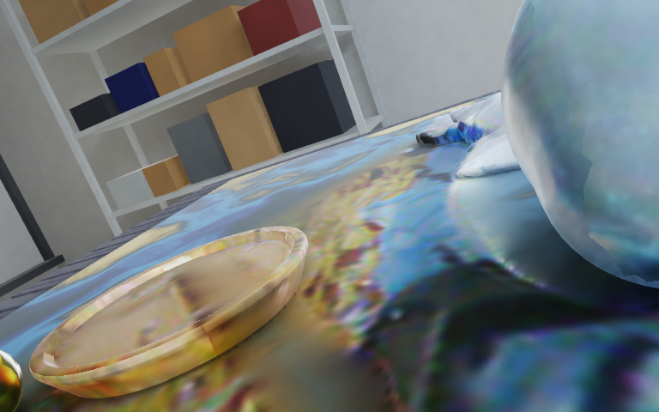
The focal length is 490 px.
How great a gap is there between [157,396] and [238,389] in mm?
41

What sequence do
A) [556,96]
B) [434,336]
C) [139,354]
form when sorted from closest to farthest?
[556,96], [434,336], [139,354]

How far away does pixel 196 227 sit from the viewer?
1.717 ft

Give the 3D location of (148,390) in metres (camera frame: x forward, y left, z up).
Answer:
(0.204, 0.076, -0.077)

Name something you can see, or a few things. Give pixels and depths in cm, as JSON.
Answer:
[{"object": "wooden dish", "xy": [128, 348], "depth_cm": 21.6}]

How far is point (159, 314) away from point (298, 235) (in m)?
0.082

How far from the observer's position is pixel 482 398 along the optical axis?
130 mm

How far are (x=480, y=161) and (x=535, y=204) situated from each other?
0.087 metres

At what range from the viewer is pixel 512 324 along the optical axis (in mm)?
157

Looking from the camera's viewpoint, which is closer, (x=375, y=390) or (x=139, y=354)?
(x=375, y=390)

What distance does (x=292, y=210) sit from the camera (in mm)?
433

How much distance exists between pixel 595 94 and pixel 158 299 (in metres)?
0.234

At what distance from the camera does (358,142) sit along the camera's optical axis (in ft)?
2.298

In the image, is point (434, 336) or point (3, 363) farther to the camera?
point (3, 363)

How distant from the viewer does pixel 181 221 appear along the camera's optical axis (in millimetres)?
604

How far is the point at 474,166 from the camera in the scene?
0.325m

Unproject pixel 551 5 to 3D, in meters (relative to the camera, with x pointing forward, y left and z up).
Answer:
(0.146, -0.067, 0.060)

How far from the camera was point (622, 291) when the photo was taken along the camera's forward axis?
0.500ft
